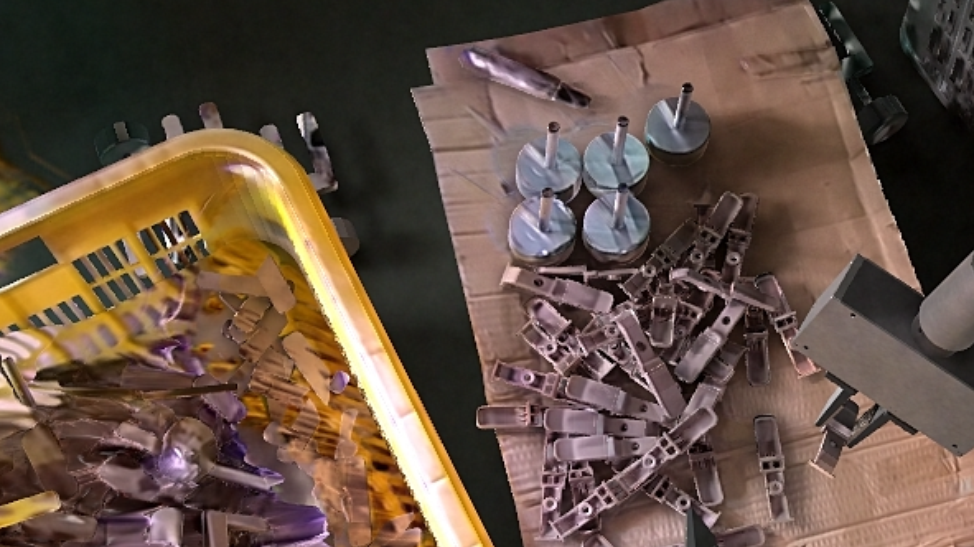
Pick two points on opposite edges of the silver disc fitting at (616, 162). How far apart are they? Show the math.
Physical size ≈ 6.4 cm
Edges: (584, 182), (644, 146)
Size in pixels = √((644 − 584)² + (182 − 146)²) = 70 px
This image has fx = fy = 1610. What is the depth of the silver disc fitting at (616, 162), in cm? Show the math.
Depth = focal length × physical size ÷ size in pixels = 1610 × 6.4 ÷ 70 = 147.2 cm
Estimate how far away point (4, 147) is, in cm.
186.2
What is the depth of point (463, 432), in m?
1.726
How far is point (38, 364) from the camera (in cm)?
158.9
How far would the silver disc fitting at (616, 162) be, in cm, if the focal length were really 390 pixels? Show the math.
Depth = focal length × physical size ÷ size in pixels = 390 × 6.4 ÷ 70 = 35.7 cm
